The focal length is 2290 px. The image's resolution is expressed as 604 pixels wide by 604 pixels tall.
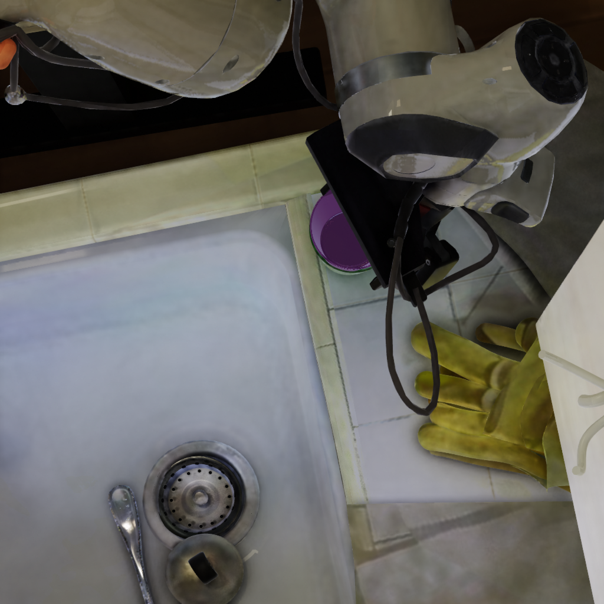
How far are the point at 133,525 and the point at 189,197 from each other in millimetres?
353

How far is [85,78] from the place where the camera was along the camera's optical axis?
2640 millimetres

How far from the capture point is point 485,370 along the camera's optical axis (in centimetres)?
203.4

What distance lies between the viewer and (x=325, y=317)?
209.2cm

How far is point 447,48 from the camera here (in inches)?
66.29

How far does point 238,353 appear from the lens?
2.277 m

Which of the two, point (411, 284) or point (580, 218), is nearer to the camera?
point (411, 284)

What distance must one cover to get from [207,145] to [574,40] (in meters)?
0.508

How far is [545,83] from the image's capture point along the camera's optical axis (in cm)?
166.3

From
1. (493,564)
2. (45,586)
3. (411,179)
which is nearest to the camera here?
(411,179)

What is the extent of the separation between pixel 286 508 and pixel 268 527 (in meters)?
0.026

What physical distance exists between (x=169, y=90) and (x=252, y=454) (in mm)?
814

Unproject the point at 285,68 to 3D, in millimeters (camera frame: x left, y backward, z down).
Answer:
(21, -2929, -299)

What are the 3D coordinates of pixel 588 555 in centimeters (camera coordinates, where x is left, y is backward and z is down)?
(-21.0, -167.9, 18.5)

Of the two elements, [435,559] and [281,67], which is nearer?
[435,559]

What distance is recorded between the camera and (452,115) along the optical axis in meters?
1.665

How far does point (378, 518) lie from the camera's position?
6.770 feet
